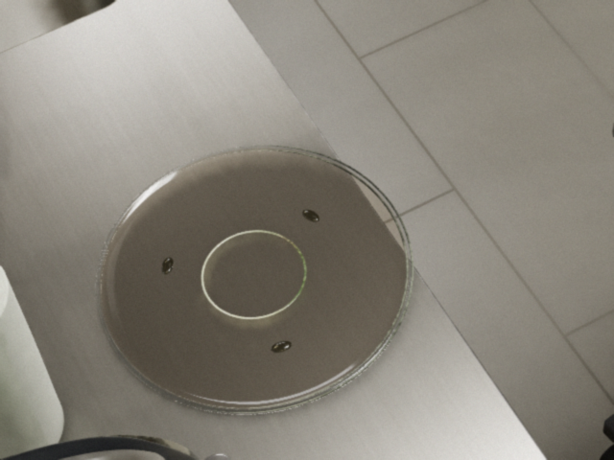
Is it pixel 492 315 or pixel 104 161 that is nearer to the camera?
pixel 104 161

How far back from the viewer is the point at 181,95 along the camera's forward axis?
142.8cm

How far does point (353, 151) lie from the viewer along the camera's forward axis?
2468 millimetres

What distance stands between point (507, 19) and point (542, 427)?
751mm

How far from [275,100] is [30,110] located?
224 millimetres

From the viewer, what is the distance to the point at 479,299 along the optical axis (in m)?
2.30

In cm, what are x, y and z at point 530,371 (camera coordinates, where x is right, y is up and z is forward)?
(31.4, -19.9, 222.4)

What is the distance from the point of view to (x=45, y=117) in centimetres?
142.6

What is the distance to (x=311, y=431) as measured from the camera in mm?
1226

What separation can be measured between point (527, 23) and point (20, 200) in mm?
1395

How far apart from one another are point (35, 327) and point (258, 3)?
56.86 inches

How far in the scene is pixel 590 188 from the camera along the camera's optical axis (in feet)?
7.85

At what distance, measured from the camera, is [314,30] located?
2617 mm

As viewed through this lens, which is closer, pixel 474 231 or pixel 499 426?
pixel 499 426

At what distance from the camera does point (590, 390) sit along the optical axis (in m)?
2.20

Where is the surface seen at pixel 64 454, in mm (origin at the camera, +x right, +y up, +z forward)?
(-155, -144, 1011)

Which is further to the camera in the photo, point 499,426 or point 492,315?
point 492,315

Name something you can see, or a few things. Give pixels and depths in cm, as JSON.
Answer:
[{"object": "glass turntable", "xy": [280, 267], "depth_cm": 131.0}]
